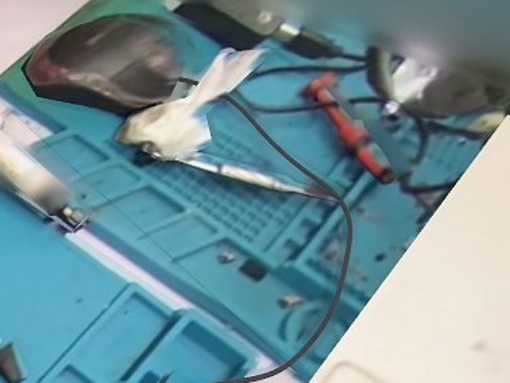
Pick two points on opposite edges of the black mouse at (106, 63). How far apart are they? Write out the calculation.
True size ≈ 9.8 cm
Edges: (35, 49), (179, 78)
Size in the image = √((179 − 35)² + (78 − 49)²) = 147 px
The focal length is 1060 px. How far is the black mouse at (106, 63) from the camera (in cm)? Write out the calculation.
Distance from the camera = focal length × true size / size in the image = 1060 × 9.8 / 147 = 70.7 cm
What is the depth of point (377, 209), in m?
0.690
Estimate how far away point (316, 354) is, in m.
0.621
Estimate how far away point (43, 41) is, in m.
0.717
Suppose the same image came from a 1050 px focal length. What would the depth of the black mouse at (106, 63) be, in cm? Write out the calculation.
Distance from the camera = focal length × true size / size in the image = 1050 × 9.8 / 147 = 70.0 cm
